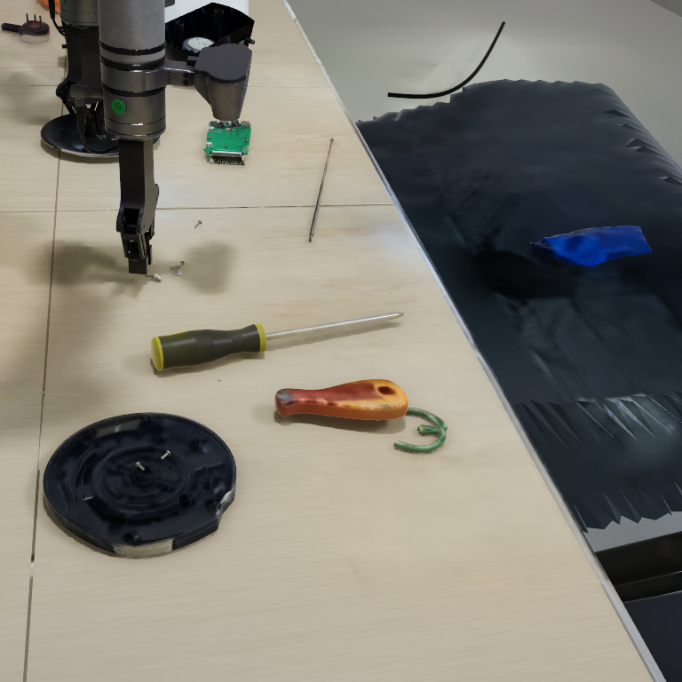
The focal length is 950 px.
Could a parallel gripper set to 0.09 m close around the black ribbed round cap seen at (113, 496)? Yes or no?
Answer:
no
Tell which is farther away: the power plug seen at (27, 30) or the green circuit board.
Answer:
the power plug
